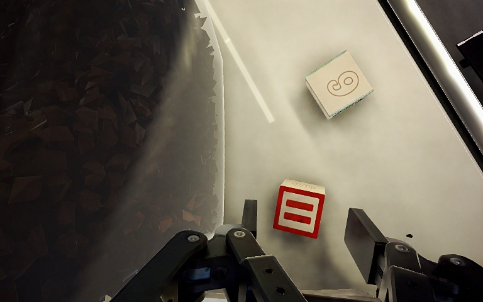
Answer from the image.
In the gripper's own coordinates, how far up or down is the point at (377, 81) from its approach axis? (in m) Use signs: + is down. -0.078
How far away along the pointing direction is the point at (261, 240) from the gripper fingertips? (in m) 0.045
you're the gripper. is the point at (399, 160) less than 0.2 m from your fingertips? Answer yes or no. yes
Is the target, the point at (261, 240), left or right of where the fingers are? left
What's the horizontal offset of the point at (377, 81) from the tool tip in this view? (in m) Positive means right. 0.056
how far forward along the gripper's pointing direction is the point at (377, 81) relative to the finger tips
(in m) 0.050
